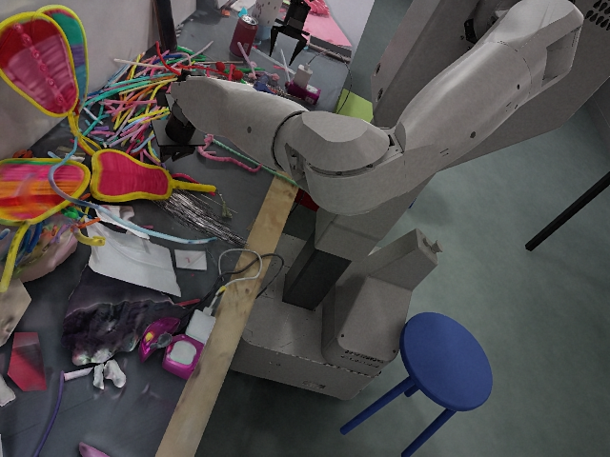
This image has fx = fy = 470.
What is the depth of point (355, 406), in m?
1.729
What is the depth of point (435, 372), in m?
1.382
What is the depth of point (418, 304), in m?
2.209
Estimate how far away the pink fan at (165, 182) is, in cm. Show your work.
Actual size ≈ 26.0 cm
Edge pixels: (92, 173), (218, 189)
Apparent size = sqrt((218 - 92)^2 + (189 - 173)^2) = 127 px
Distance from the camera = focal length * actual size / apparent size = 470 * 26.0 / 127 = 96.2 cm
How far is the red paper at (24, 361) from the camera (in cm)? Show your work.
Actual size ≈ 9.1 cm
Edge pixels: (23, 332), (27, 391)
Apparent size = sqrt((27 - 23)^2 + (391 - 332)^2) = 59 px
Distance from the camera = focal length * actual size / apparent size = 470 * 9.1 / 59 = 72.5 cm
